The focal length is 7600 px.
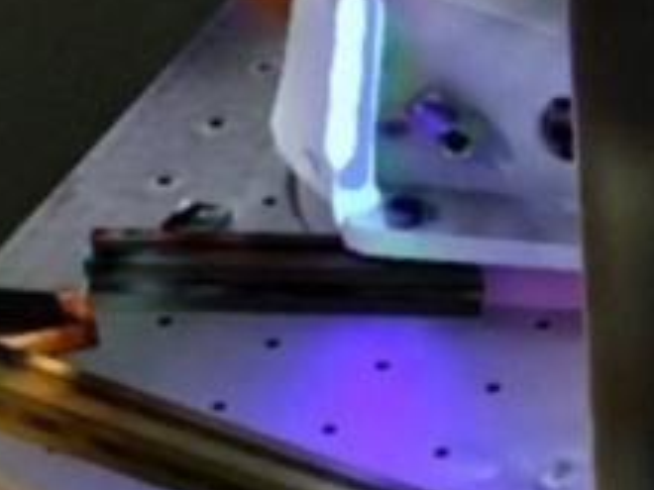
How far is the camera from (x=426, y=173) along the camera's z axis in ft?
8.14

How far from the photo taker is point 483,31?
2447 millimetres

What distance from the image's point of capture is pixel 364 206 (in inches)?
97.64

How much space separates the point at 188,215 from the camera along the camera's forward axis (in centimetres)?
251.7

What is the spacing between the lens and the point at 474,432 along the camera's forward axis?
2424mm

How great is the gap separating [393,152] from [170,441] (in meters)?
0.15

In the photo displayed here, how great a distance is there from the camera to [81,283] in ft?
8.25

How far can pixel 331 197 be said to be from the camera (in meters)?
2.50

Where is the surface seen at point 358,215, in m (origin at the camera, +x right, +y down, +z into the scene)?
(0.010, -0.010, 2.477)

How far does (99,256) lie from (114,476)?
0.337ft

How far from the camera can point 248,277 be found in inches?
97.80

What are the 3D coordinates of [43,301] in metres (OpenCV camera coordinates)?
(-0.092, 0.018, 2.478)

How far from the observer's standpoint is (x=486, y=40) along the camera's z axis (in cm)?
244.9

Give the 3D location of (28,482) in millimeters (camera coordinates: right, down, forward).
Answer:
(-95, 75, 2415)
